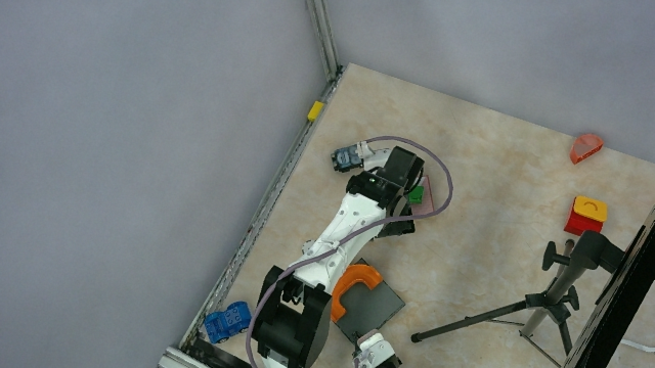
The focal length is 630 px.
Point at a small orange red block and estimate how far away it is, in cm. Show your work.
Position in the image: (592, 141)
Endpoints: (569, 155), (599, 137)
Apparent size = √((599 − 569)² + (155 − 137)²) = 35 px
True size ≈ 6.7 cm
Distance = focal length × true size ÷ apparent size = 630 × 6.7 ÷ 35 = 120.6 cm
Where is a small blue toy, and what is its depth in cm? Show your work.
Position in the image: (217, 324)
Endpoints: (206, 332), (251, 312)
Apparent size = √((251 − 206)² + (332 − 312)²) = 49 px
True size ≈ 9.8 cm
Distance = focal length × true size ÷ apparent size = 630 × 9.8 ÷ 49 = 126.0 cm
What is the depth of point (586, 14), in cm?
100.6
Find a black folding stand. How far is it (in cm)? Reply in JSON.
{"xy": [622, 305], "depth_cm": 74.3}
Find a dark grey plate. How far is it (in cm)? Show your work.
Position in the image: (360, 301)
Endpoints: (339, 329), (389, 286)
Apparent size = √((389 − 339)² + (329 − 286)²) = 66 px
True size ≈ 12.8 cm
Distance = focal length × true size ÷ apparent size = 630 × 12.8 ÷ 66 = 122.2 cm
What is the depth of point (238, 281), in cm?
129.4
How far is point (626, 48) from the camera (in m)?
1.03
